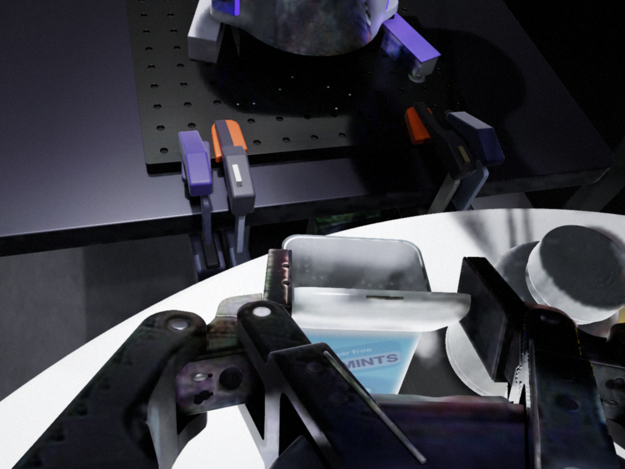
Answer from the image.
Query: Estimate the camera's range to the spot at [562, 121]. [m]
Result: 0.543 m.
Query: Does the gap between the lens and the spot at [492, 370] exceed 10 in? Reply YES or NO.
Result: NO.
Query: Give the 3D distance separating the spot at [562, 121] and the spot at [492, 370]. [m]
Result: 0.478 m.
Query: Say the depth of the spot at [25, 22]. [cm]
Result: 50.5 cm.
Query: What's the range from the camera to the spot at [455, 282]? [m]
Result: 0.312 m.
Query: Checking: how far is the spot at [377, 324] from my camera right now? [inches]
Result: 6.5 in.
